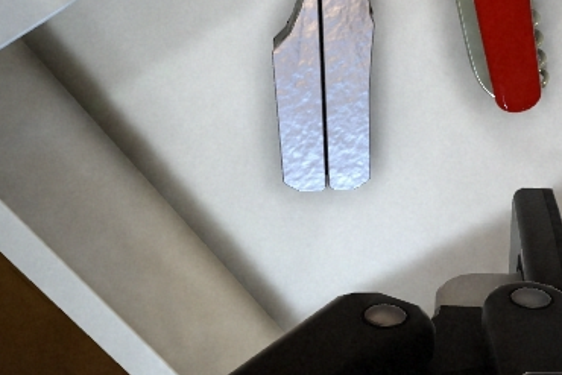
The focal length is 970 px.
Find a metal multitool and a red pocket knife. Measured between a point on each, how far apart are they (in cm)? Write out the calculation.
Metal multitool: at (319, 97), depth ≈ 33.8 cm
Red pocket knife: at (489, 32), depth ≈ 32.8 cm
Difference across the image ≈ 6.3 cm
Depth difference = 33.8 - 32.8 = 1.0 cm
Total distance = sqrt(difference across the image^2 + depth difference^2) = sqrt(6.3^2 + 1.0^2) = 6.4 cm
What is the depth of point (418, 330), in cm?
11.3
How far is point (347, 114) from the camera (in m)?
0.342
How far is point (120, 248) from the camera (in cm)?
32.1
